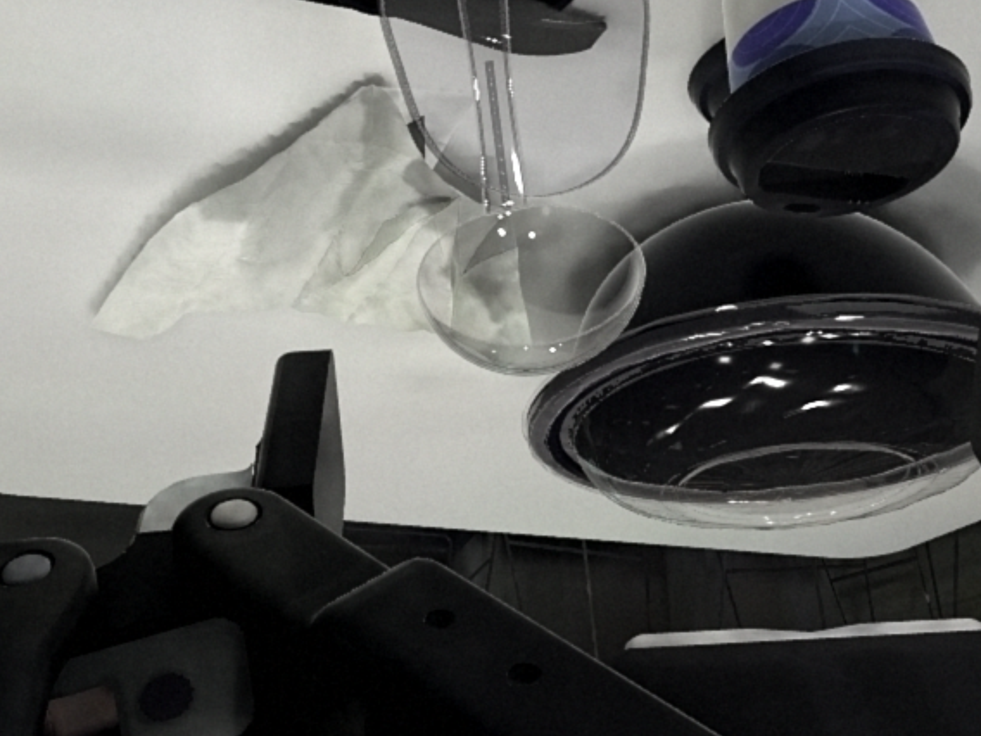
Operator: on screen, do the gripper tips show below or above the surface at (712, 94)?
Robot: Below.
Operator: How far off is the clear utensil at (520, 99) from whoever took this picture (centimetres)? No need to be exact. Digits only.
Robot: 24
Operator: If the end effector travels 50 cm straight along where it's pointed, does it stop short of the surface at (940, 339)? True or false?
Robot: False.
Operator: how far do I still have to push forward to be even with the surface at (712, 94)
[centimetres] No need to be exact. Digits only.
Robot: 33
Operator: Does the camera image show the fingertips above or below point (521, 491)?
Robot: Above.
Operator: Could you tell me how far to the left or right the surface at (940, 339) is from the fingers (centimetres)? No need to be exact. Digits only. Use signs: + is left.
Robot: -20
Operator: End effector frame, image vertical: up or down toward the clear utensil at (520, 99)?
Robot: up
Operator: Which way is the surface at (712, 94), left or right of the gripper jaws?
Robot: right
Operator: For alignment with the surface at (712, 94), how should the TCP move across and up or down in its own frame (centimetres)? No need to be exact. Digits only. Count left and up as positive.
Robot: [-10, -4]
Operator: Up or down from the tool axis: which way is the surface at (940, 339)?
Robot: down
